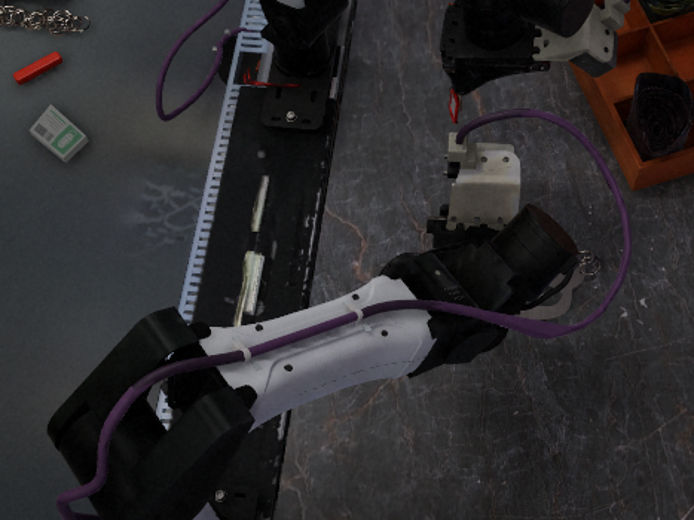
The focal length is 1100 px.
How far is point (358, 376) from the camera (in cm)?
75.3
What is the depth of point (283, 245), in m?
1.19
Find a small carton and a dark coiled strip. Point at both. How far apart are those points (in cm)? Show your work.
Small carton: at (55, 130), depth ≈ 124.2 cm
Dark coiled strip: at (666, 131), depth ≈ 120.1 cm
Gap in the image plane ≈ 68.3 cm
Depth gap = 124.2 − 120.1 = 4.1 cm
Distance = √(gap in the image plane² + depth gap²) = √(68.3² + 4.1²) = 68.4 cm
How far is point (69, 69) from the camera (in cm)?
129.4
